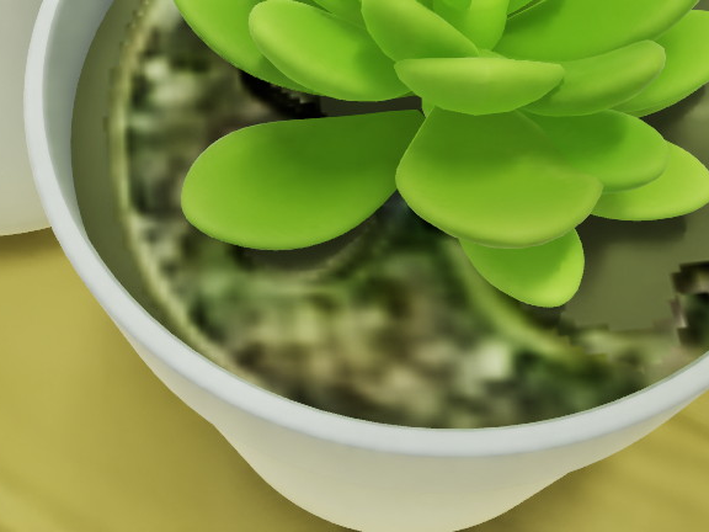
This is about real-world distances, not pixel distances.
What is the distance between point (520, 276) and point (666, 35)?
30 millimetres

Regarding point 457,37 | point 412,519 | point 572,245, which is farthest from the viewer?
point 412,519

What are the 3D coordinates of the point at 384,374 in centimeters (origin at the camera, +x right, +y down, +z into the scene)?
(0.3, 1.2, 11.8)

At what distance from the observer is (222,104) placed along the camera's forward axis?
5.23 inches

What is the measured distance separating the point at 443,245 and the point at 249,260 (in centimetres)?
2.2

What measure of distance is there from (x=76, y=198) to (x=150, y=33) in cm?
2.5

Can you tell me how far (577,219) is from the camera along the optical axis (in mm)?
99

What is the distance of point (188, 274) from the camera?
12.3cm

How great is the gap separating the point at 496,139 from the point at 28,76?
52 mm

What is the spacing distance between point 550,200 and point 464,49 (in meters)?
0.016

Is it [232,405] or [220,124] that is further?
[220,124]

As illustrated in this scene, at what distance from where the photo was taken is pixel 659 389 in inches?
4.14

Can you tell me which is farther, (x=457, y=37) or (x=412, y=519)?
(x=412, y=519)

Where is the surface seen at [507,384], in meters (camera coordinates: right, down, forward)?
(0.016, 0.013, 0.117)

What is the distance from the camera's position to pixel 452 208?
0.101 m

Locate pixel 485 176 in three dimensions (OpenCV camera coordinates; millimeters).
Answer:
(13, -9, 108)

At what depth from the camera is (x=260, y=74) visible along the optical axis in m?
0.113

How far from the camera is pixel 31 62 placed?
0.399 feet

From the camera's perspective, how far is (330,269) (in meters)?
0.123

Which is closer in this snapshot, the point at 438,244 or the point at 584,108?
the point at 584,108

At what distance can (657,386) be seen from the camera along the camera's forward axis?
10.5 cm

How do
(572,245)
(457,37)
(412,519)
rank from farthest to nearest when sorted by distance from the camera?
(412,519) → (572,245) → (457,37)

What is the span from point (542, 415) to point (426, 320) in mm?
16
